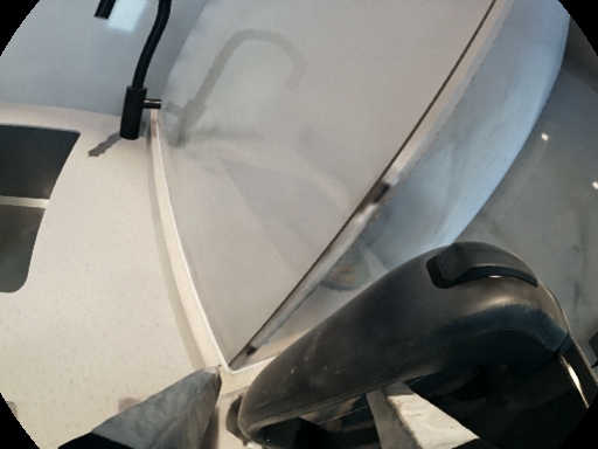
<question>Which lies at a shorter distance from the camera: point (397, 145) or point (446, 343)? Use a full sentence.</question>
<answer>When point (397, 145) and point (446, 343) are compared by distance to the camera, the closer is point (446, 343).</answer>
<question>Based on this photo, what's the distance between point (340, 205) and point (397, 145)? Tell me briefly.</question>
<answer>distance from point (340, 205) to point (397, 145) is roughly 3.4cm</answer>
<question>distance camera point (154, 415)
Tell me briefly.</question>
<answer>The camera sees point (154, 415) at a depth of 3.8cm.</answer>
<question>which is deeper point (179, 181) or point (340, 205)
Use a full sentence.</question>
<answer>Looking at point (179, 181) and point (340, 205), the one further back is point (179, 181).</answer>
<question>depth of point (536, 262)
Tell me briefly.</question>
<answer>Along the camera's viewing axis, point (536, 262) is 26.4cm out.</answer>
